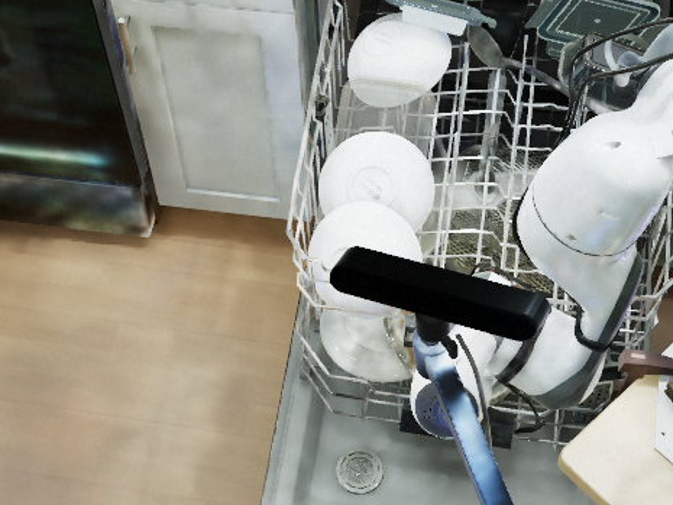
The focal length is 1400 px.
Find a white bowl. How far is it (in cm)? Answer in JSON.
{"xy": [363, 171], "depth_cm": 195.8}
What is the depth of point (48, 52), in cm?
227.0
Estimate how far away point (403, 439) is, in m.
2.272
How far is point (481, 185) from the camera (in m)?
2.072
